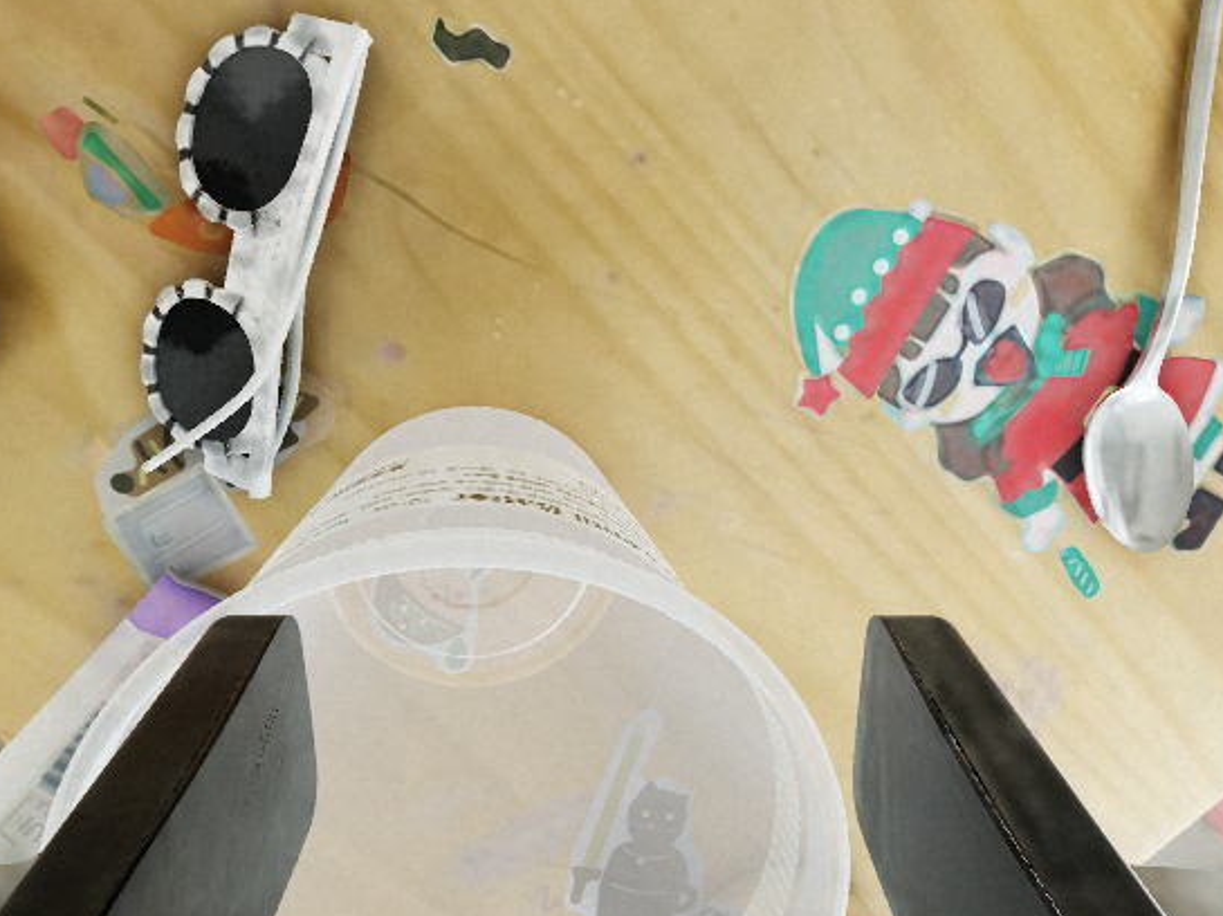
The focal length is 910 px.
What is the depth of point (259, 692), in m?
0.071
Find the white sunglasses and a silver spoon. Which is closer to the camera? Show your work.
White sunglasses: at (250, 111), depth ≈ 21.7 cm
Silver spoon: at (1145, 479), depth ≈ 27.6 cm
Comparison: 21.7 < 27.6
Closer to the camera: white sunglasses
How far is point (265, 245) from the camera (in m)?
0.214
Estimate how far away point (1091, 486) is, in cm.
26.9
